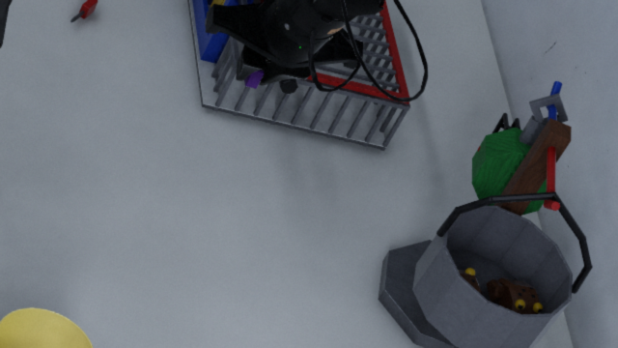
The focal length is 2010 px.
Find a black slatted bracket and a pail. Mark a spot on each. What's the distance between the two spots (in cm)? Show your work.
Black slatted bracket: at (506, 125), depth ~ 179.0 cm
Pail: at (511, 245), depth ~ 175.2 cm
Offset in the image plane ~ 10.5 cm
Depth offset = 179.0 - 175.2 = 3.8 cm
Total distance = sqrt(offset in the image plane**2 + depth offset**2) = sqrt(10.5**2 + 3.8**2) = 11.2 cm
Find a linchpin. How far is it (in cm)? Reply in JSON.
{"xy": [83, 11], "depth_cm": 191.6}
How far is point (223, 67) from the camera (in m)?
1.94
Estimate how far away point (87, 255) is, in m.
1.69
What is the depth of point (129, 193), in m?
1.77
